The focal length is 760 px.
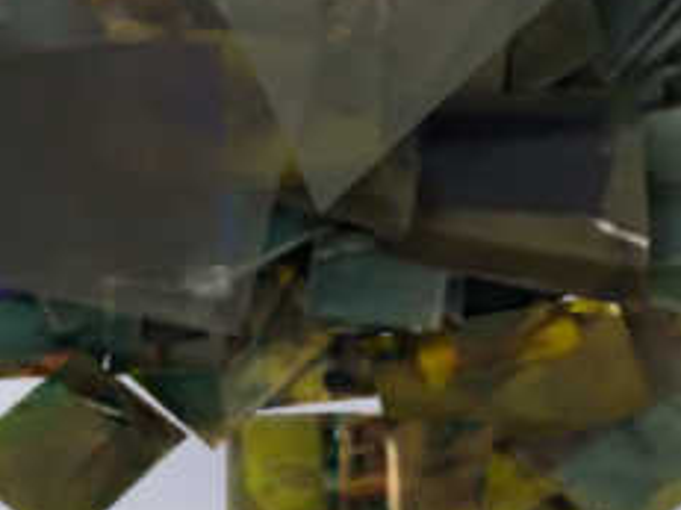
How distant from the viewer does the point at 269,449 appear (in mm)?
149

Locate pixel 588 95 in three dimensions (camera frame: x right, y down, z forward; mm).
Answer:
(40, -26, 137)

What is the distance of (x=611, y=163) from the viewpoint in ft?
0.448

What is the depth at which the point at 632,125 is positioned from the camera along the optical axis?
0.448 feet

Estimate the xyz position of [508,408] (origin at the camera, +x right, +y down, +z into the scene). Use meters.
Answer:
(0.029, 0.029, 0.140)

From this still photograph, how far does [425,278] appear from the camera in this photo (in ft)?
0.456

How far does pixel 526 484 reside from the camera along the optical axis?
0.144 m

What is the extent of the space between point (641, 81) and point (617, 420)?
6.1 cm

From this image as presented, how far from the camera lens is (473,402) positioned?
14.0cm

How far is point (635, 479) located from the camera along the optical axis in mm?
147

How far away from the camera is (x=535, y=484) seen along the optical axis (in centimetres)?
14.4

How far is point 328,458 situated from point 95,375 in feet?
0.162

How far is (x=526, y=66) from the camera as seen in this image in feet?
0.461

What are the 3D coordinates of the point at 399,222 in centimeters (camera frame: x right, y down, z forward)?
(0.9, -0.5, 13.4)

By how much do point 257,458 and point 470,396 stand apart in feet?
0.144
